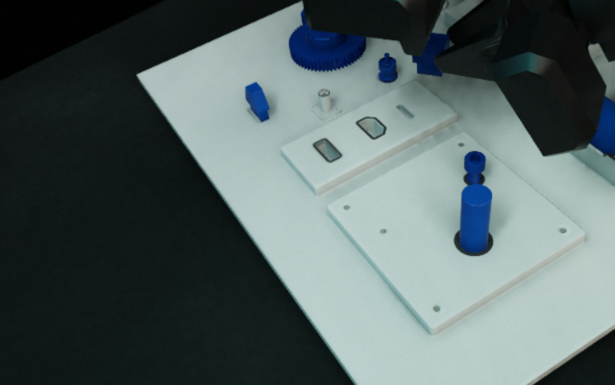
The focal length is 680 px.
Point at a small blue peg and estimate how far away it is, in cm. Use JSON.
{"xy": [391, 73], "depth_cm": 51.3}
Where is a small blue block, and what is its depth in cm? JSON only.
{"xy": [257, 106], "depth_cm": 49.5}
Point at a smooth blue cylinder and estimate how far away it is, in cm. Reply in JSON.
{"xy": [470, 219], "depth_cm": 37.3}
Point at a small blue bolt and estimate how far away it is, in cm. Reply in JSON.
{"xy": [473, 175], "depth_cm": 42.2}
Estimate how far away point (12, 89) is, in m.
0.588
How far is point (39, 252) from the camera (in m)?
0.458
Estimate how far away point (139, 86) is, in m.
0.568
